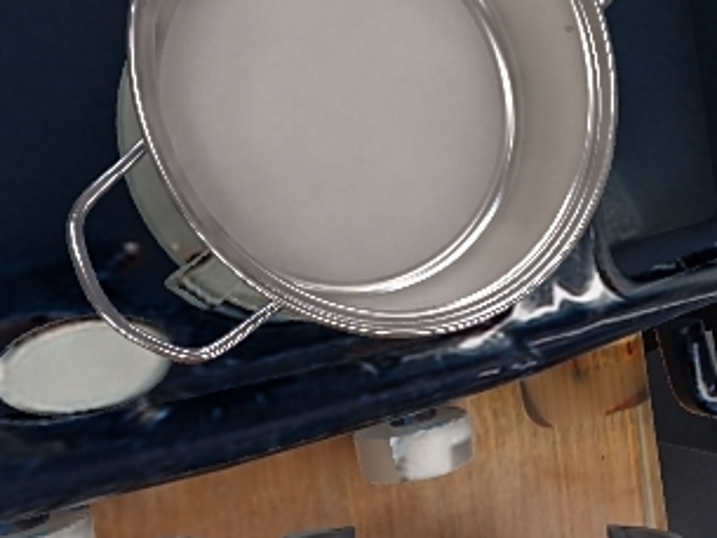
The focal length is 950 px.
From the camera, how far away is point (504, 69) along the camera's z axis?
22.0cm

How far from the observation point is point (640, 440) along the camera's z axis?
0.299 meters

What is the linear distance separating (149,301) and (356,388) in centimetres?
4.9

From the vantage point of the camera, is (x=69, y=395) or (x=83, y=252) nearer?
(x=83, y=252)

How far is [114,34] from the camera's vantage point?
20.1 cm

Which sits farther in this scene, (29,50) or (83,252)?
(29,50)

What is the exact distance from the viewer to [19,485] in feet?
0.621

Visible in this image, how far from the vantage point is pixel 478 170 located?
0.217m

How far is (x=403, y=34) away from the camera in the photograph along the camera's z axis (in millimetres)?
211

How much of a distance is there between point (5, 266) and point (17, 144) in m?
0.024

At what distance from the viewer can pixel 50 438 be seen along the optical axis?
0.191 m

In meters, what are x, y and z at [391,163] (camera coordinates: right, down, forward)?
(0.008, -0.023, 0.209)

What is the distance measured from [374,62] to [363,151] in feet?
0.067

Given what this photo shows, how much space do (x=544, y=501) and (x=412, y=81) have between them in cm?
14.1

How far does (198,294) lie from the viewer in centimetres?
19.4

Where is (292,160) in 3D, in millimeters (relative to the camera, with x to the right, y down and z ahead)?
(-13, -23, 200)

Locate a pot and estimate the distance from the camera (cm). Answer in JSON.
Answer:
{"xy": [320, 43], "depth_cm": 20.3}
